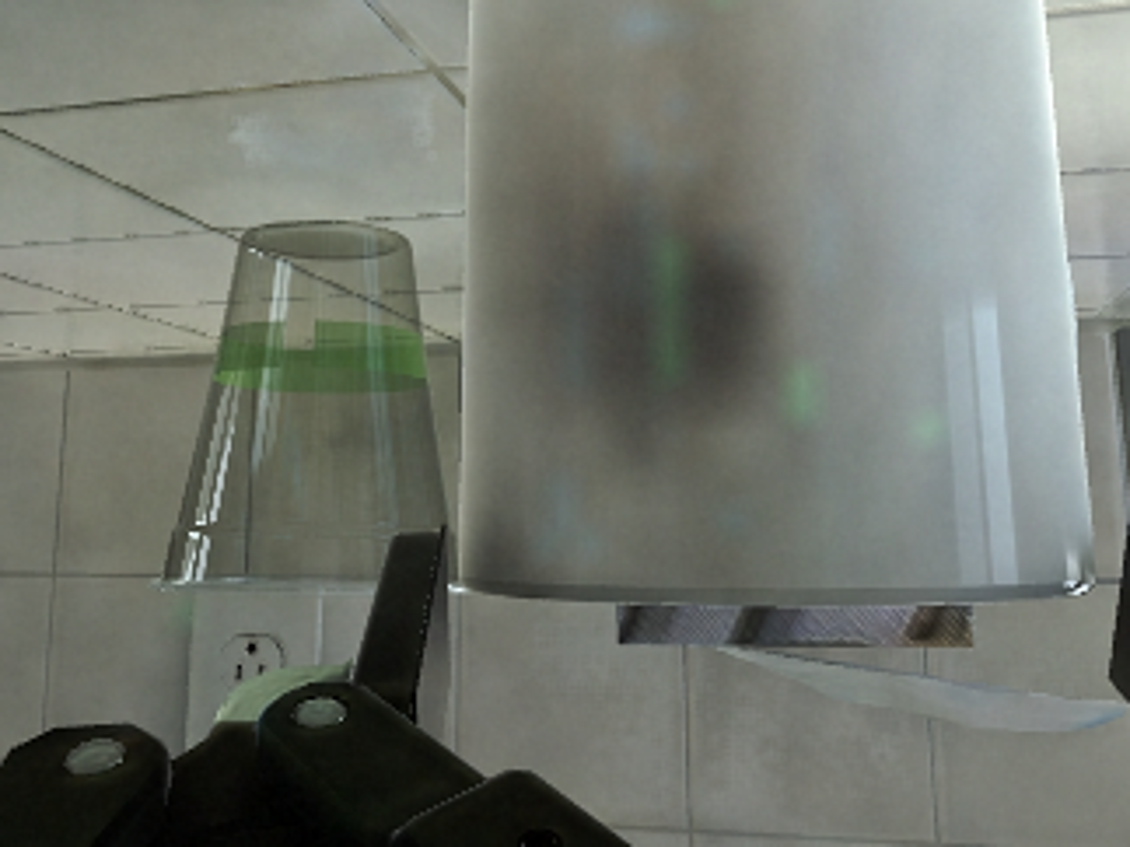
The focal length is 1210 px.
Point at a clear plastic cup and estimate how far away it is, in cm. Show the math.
Location: (327, 414)
Edge pixels: (307, 220), (307, 597)
Apparent span = 597 − 220 = 377 px
True span ≈ 11.0 cm
Distance = focal length × true span / apparent span = 1210 × 11.0 / 377 = 35.3 cm
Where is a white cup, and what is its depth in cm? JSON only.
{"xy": [876, 306], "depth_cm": 13.3}
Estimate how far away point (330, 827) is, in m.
0.095
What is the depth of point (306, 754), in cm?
10.0
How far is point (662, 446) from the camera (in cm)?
13.3
